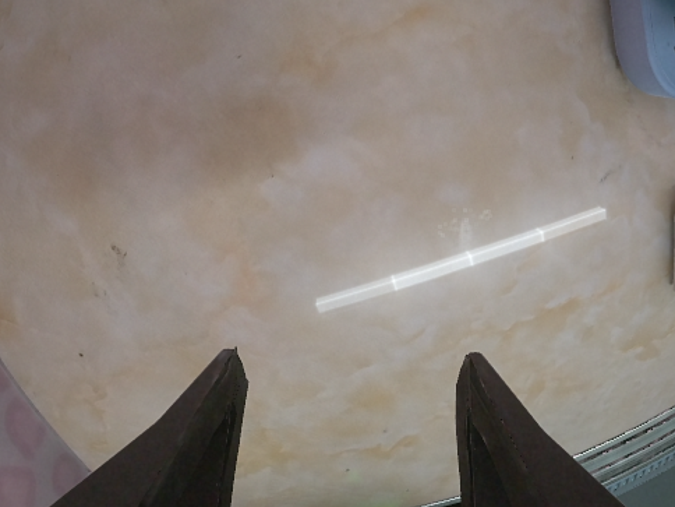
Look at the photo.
Please report the distance between the lens and point (375, 416). Give it in cm. Answer in JSON.
=> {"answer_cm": 24.4}
In this picture, how far from the camera is point (370, 49)? Give it in cm. Answer in JSON.
=> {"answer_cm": 16.1}
Tell me the distance from the camera to point (96, 140). Give it in cm. Answer in JSON.
=> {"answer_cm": 17.4}
Using depth, how far is point (375, 416) from point (307, 467)? Give it in cm. Answer in JSON.
=> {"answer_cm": 7.1}
Which is nearest the camera out of point (63, 486) and point (140, 425)? Answer in JSON.
=> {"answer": "point (140, 425)"}
depth from camera for point (307, 467)
Give it in cm. Answer in JSON.
=> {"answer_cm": 26.6}
Depth to point (152, 194), please. Give it in cm. Answer in JSON.
=> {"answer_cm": 18.6}
